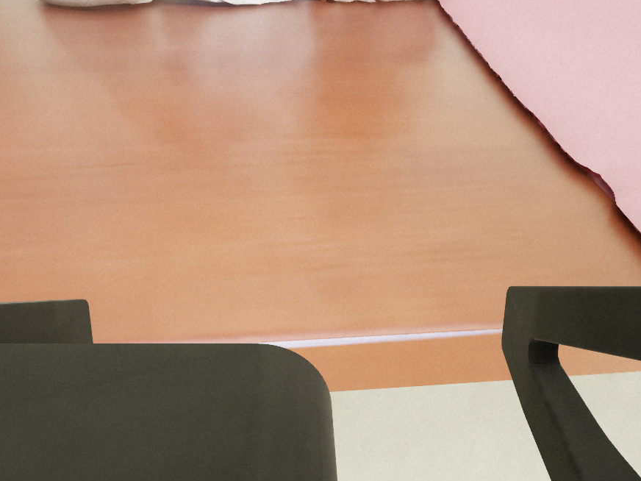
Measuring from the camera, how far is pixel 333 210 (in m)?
0.269

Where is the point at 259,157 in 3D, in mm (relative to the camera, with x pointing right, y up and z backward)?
(-31, 43, -305)

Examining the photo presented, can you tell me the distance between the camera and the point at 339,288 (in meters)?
0.228

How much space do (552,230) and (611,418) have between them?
3.432 ft

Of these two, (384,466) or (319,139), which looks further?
(384,466)

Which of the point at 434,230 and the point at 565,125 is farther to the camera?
the point at 565,125

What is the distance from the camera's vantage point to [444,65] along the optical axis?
402 millimetres

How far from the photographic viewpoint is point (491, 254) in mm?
246

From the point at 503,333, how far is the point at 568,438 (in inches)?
1.19

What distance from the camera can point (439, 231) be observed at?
10.15 inches

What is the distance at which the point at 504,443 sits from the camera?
1093 mm

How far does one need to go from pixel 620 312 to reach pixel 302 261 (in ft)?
0.537

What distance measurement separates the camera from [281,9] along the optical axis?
49.1 centimetres

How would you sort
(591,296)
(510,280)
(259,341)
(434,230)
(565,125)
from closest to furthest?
(591,296) < (259,341) < (510,280) < (434,230) < (565,125)

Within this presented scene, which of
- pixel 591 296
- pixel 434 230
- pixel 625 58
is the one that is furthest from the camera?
pixel 625 58

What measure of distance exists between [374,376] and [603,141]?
178 mm

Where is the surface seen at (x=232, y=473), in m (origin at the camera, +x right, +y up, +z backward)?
(-0.005, -0.013, -0.033)

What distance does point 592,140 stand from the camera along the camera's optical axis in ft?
1.002

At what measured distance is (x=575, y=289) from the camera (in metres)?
0.097

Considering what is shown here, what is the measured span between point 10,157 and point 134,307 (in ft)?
0.458

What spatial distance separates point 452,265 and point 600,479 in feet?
0.482

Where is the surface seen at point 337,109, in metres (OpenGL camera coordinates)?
(0.010, 0.076, -0.348)

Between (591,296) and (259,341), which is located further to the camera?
(259,341)
